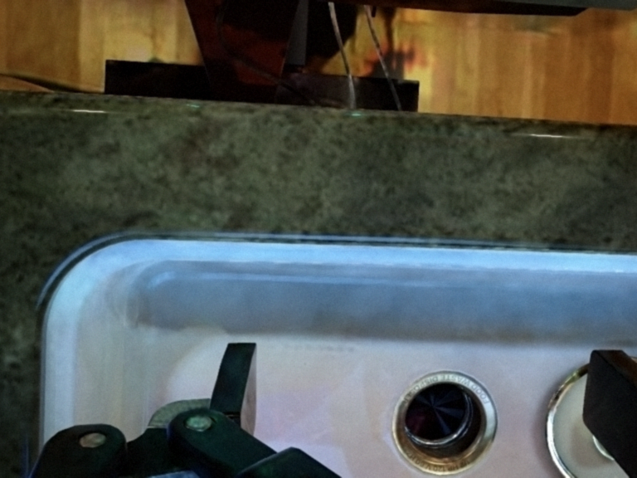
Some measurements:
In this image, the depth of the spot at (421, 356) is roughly 65 cm.
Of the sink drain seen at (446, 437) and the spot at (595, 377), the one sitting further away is the sink drain seen at (446, 437).
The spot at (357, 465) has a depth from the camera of 65 cm.
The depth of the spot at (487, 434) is 67 cm.
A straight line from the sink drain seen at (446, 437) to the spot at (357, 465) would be 12 cm long.
